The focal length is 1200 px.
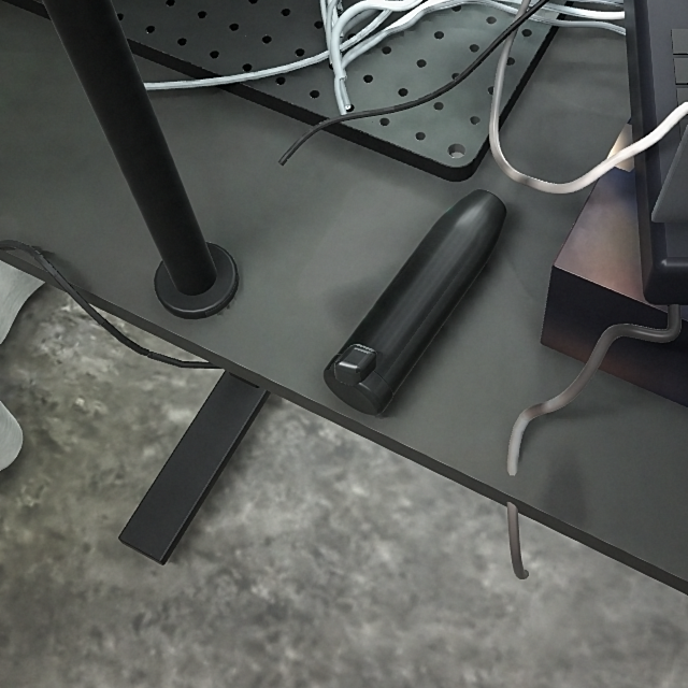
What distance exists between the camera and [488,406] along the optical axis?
68.2 cm

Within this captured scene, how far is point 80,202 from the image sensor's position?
0.765 metres

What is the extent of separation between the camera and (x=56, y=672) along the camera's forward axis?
1596mm

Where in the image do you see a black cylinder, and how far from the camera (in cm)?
(373, 386), 65.2 cm

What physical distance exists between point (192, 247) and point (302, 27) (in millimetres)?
203

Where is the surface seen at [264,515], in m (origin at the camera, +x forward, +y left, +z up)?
(1.675, 0.110, -0.240)

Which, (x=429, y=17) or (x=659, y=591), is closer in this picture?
(x=429, y=17)

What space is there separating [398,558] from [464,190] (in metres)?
0.972

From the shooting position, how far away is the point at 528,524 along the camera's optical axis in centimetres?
164.8

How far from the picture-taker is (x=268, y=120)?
30.77 inches

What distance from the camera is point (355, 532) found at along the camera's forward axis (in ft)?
5.437

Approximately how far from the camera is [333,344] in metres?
0.706

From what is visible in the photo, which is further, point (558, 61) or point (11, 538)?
point (11, 538)

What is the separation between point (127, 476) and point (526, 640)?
0.600m

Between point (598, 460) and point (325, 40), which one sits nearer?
point (598, 460)

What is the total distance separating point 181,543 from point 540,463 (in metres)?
1.076

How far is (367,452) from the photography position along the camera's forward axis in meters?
1.708

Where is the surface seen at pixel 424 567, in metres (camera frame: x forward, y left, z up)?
(1.630, -0.109, -0.303)
